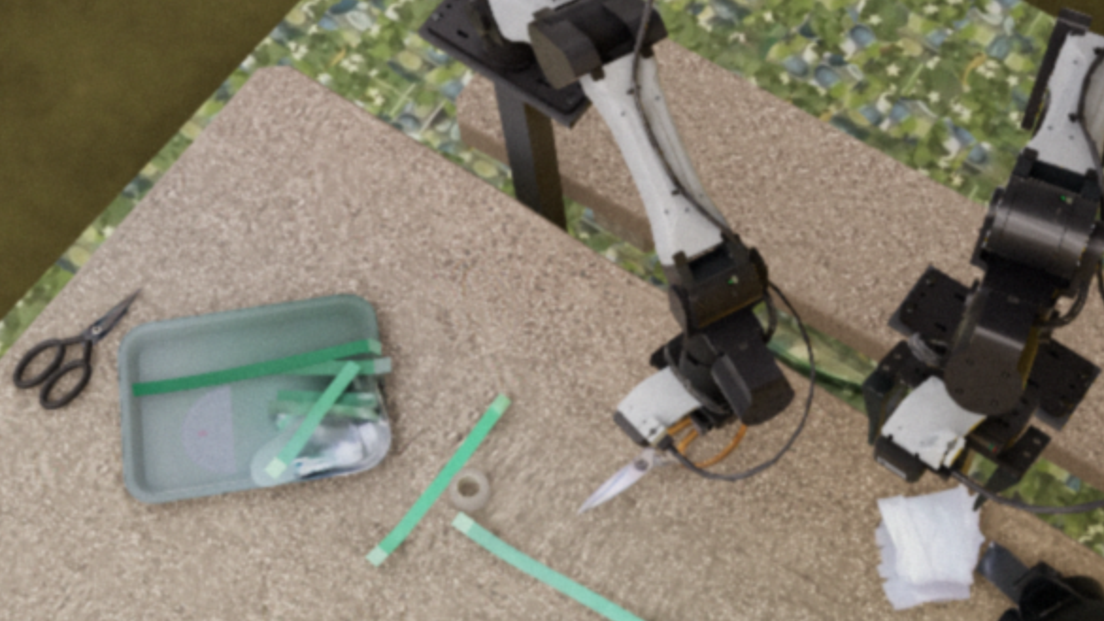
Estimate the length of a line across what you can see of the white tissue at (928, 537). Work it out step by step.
True size ≈ 11.2 cm
Endpoints: (921, 496), (939, 602)
Apparent size = √((939 - 921)² + (602 - 496)²) = 108 px
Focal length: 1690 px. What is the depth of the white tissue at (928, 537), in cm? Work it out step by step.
Distance = focal length · true size / apparent size = 1690 · 11.2 / 108 = 175.3 cm
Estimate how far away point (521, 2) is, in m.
1.618
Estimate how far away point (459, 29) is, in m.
1.858
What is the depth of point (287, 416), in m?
1.807
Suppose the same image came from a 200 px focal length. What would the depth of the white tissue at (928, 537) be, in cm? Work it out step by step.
Distance = focal length · true size / apparent size = 200 · 11.2 / 108 = 20.7 cm
